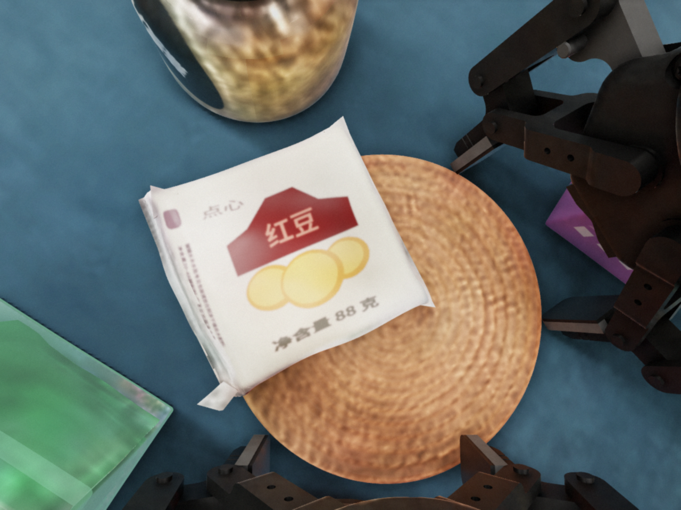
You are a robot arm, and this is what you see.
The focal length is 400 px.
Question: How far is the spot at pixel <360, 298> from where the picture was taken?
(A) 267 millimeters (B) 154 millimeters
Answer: (B)

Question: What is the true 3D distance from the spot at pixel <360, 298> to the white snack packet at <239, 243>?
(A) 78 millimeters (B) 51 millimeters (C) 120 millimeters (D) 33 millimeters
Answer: (B)

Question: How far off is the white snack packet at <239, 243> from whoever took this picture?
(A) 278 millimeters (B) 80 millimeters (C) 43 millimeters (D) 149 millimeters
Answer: (D)

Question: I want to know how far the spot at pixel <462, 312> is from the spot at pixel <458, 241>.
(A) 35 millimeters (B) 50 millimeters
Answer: (A)

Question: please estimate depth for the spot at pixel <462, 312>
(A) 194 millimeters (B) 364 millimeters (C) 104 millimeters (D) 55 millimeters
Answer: (A)

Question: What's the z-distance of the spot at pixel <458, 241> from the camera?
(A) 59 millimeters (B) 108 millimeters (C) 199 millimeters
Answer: (C)

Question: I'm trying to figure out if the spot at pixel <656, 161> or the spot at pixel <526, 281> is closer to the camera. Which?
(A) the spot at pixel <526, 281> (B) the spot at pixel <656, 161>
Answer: (B)

